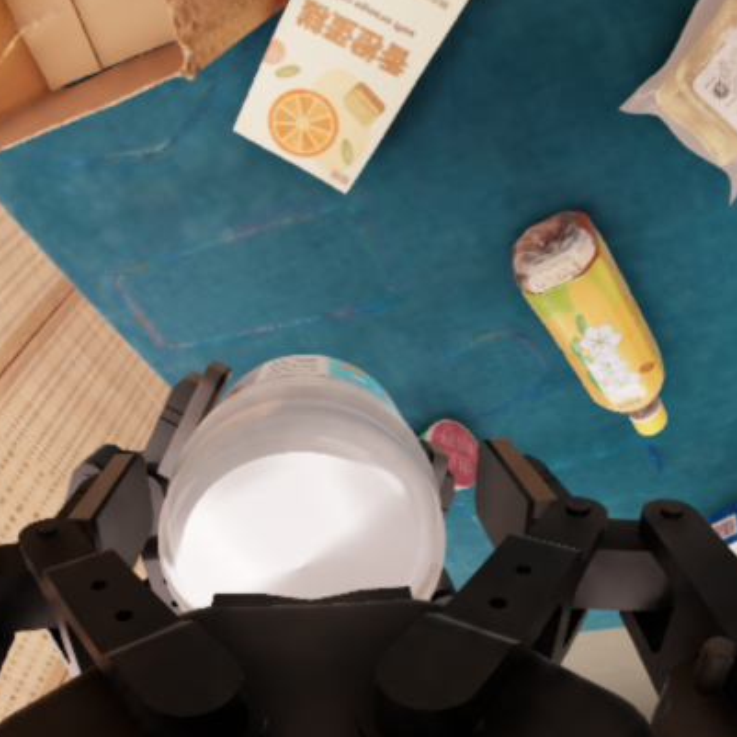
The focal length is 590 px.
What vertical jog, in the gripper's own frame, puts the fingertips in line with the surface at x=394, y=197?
up by 79 millimetres
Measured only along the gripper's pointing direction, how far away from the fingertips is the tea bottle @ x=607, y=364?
around 227 millimetres
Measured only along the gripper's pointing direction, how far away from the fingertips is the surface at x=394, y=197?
around 288 millimetres
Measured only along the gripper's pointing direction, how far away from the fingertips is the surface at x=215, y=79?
around 280 millimetres
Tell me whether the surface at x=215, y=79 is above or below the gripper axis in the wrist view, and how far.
up by 165 millimetres
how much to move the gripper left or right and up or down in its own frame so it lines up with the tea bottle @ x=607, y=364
right by 211 millimetres, then down by 30 millimetres
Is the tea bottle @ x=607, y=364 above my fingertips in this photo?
yes
